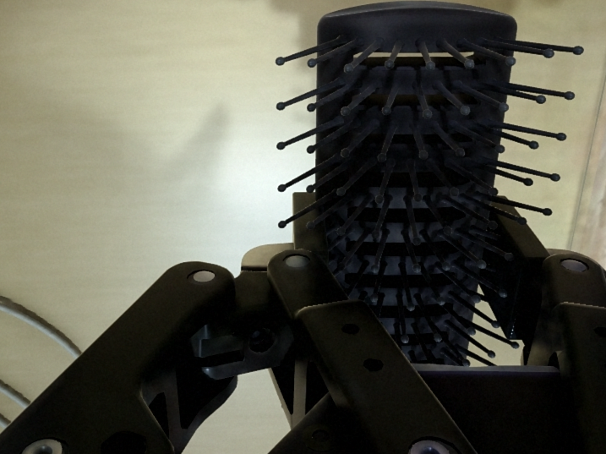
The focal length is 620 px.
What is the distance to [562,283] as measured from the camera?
12.0 cm

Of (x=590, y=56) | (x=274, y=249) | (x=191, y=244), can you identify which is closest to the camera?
(x=274, y=249)

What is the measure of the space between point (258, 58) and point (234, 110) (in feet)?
0.068

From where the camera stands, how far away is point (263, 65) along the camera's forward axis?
219 millimetres

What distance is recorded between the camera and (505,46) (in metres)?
0.129

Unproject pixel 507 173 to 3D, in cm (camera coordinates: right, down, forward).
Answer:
(4.5, -1.2, 13.6)

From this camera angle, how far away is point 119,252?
252 millimetres

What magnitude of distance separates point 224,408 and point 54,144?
142mm

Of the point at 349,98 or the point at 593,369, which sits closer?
the point at 593,369

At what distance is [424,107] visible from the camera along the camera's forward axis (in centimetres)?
12.4

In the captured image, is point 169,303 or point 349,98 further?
point 349,98

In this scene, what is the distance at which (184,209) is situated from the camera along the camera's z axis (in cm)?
24.3

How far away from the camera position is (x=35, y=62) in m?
0.217

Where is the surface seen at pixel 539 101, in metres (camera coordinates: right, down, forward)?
(0.047, -0.025, 0.125)

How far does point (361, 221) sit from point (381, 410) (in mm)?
76

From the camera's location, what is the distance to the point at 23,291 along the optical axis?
0.850 ft

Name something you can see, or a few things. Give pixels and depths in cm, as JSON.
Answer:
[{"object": "black hair brush", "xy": [375, 178], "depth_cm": 15.4}]

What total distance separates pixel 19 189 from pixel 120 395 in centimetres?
17.6
